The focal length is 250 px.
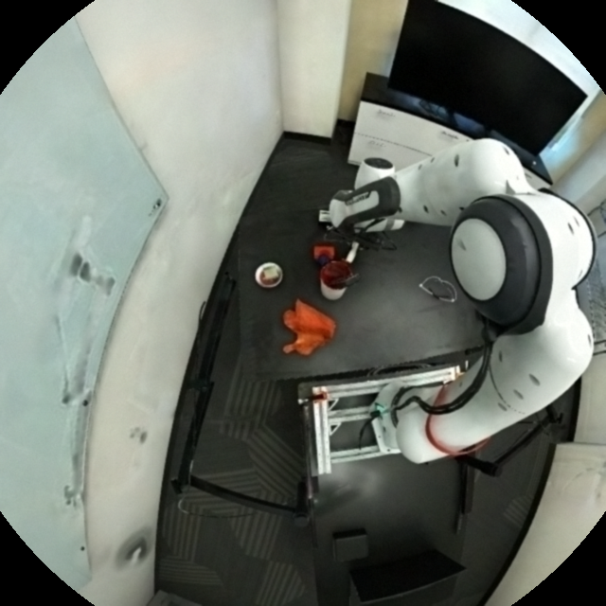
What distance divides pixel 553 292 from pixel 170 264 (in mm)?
1238

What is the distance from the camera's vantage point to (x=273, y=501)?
1276 mm

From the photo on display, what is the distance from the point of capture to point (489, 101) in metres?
1.095

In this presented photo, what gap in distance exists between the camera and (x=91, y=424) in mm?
631

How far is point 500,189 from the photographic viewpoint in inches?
7.30

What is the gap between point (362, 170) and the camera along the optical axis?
0.516 metres

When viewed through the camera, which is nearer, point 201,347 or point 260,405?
point 260,405

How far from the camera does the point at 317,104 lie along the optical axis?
5.589 feet

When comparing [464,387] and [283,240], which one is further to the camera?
[283,240]

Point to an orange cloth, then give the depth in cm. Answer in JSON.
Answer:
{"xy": [309, 335], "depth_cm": 73.4}

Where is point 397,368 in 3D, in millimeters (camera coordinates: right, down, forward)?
(565, 394, 1412)

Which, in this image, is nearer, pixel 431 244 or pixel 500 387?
pixel 500 387

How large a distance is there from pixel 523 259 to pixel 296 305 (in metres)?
0.658

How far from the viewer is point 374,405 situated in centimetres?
67.7

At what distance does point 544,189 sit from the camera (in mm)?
182

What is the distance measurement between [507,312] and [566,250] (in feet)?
0.267

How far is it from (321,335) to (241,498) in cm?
50.2

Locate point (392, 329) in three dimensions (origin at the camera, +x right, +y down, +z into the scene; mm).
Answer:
(286, 86, 772)
